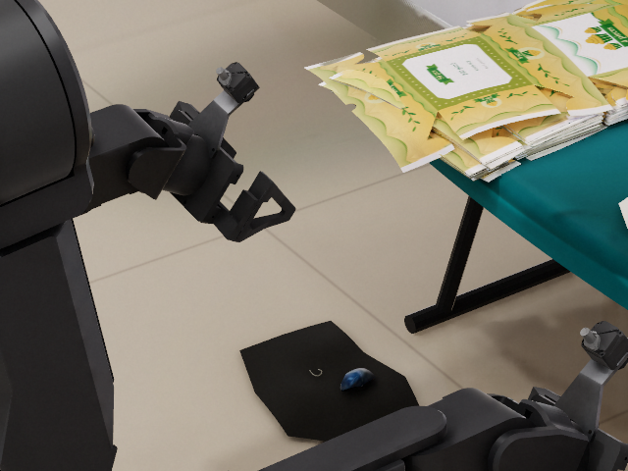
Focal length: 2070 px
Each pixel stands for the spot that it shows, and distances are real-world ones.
| distance the spot at x=144, y=99 to the spot at x=486, y=100 | 0.94 m |
| Euclidean distance the flat yellow packaging near x=482, y=101 to the spot at x=315, y=248 | 0.52 m |
| farthest of the flat yellow packaging near x=482, y=101 and the spot at x=315, y=248 | The spot at x=315, y=248 |
| the spot at x=144, y=99 camera distance | 3.10 m |
| the spot at x=242, y=355 vs the spot at x=522, y=443 closest | The spot at x=522, y=443 |
| the spot at x=572, y=150 distance from viewpoint | 2.25 m |
| true distance the spot at x=522, y=443 to the spot at x=572, y=150 | 0.84 m |
| the spot at x=551, y=386–the spot at x=242, y=355 distance | 0.38 m |
